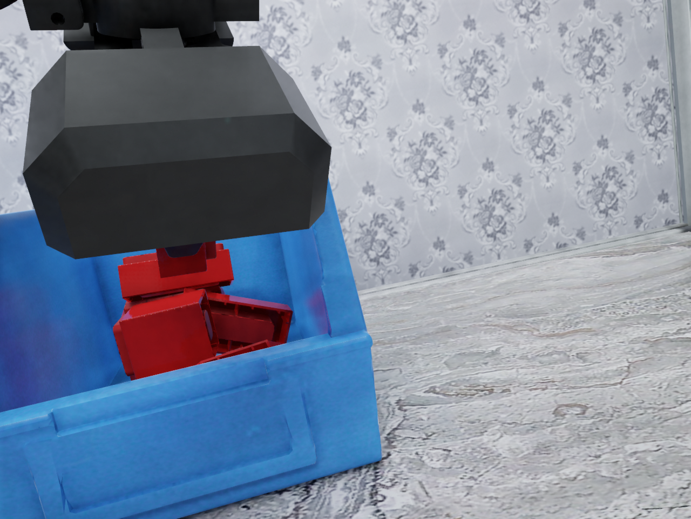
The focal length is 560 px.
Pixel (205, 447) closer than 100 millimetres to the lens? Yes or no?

No

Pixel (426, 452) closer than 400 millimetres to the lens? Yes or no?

Yes

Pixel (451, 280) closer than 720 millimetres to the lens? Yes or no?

Yes

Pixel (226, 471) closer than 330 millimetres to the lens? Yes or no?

Yes

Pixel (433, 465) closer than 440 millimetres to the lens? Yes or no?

Yes

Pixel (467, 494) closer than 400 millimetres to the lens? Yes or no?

Yes

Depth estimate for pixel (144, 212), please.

Approximately 114 millimetres

